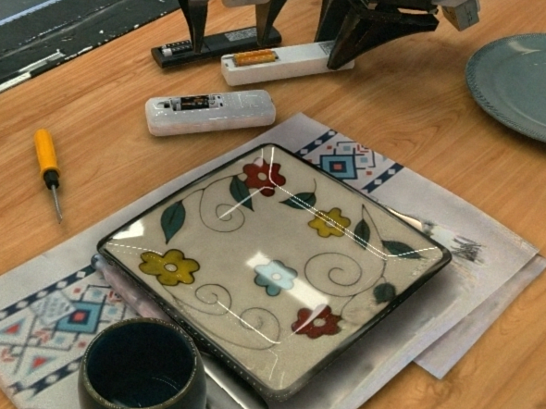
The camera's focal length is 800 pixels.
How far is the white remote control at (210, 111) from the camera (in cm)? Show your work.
Physical span ~ 13.2 cm
Endpoints: (146, 117), (274, 107)
Span in the image = sqrt((274 - 146)**2 + (117 - 107)**2) = 128 px
Distance = focal length * physical span / span in the image = 800 * 13.2 / 128 = 82.5 cm
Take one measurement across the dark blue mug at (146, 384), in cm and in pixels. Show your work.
Physical span ~ 8.3 cm
Endpoints: (77, 384), (206, 384)
Span in the image = 206 - 77 = 129 px
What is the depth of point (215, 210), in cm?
70.5
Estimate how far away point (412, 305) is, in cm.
63.3
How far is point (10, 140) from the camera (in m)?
0.811
